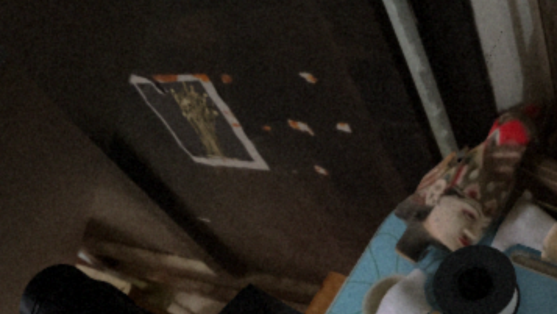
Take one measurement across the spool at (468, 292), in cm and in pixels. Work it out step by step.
Physical span ≈ 8.3 cm
Edges: (435, 300), (516, 282)
Apparent span = √((516 − 435)² + (300 − 282)²) = 83 px
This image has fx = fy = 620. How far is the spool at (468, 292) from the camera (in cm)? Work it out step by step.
Depth = focal length × physical span / apparent span = 620 × 8.3 / 83 = 62.0 cm
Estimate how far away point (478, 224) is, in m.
0.654
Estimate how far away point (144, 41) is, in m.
0.731
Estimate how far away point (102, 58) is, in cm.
77.9
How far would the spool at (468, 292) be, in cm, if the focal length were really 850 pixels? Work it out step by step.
Depth = focal length × physical span / apparent span = 850 × 8.3 / 83 = 85.0 cm
